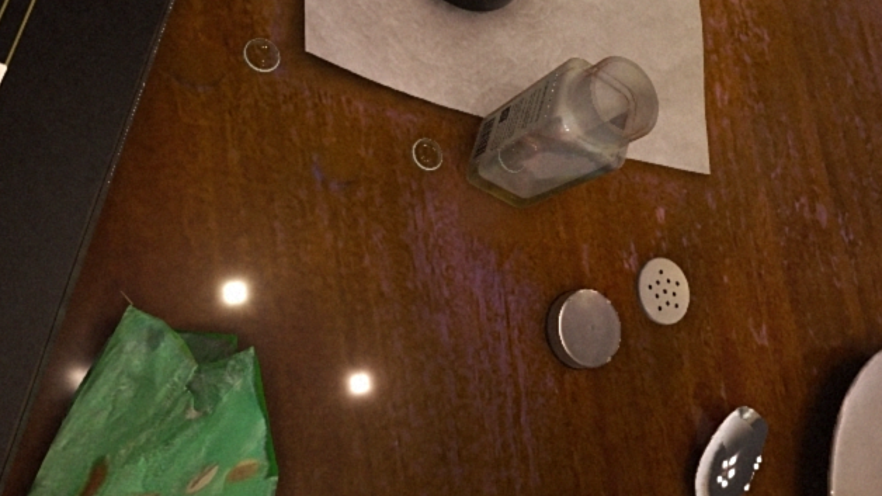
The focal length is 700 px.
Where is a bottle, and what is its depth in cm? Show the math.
Pixel: (532, 141)
Edge pixels: (529, 86), (592, 179)
Apparent span = sqrt((592 - 529)^2 + (179 - 86)^2) = 112 px
Physical span ≈ 5.5 cm
Distance = focal length * physical span / apparent span = 700 * 5.5 / 112 = 34.4 cm
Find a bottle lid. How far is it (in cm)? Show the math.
Pixel: (596, 339)
Edge pixels: (582, 289), (582, 369)
Apparent span = 369 - 289 = 80 px
Physical span ≈ 4.2 cm
Distance = focal length * physical span / apparent span = 700 * 4.2 / 80 = 36.8 cm
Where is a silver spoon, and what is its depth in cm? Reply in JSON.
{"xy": [729, 460], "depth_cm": 41.2}
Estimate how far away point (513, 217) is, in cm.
38.5
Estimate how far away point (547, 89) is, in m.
0.325
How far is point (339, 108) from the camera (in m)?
0.351
